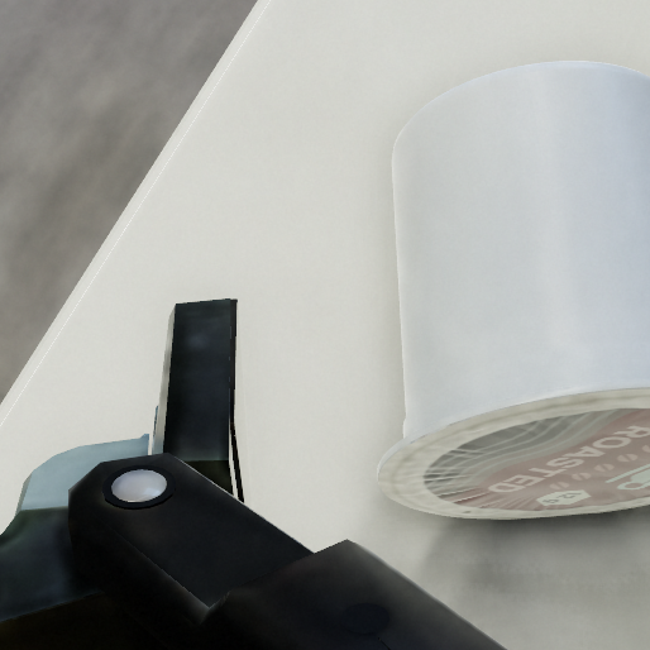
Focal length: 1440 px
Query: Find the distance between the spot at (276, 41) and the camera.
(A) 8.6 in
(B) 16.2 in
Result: (A)
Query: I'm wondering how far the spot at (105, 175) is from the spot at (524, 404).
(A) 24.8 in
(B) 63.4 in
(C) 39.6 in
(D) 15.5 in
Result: (C)
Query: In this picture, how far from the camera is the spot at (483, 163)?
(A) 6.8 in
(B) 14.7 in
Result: (A)
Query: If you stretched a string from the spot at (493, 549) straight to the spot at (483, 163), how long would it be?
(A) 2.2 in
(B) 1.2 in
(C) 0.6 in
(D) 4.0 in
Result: (A)
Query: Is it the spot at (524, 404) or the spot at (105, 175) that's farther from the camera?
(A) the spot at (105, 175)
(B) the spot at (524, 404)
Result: (A)
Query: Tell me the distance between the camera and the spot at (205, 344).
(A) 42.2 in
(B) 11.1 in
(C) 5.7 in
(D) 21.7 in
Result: (C)
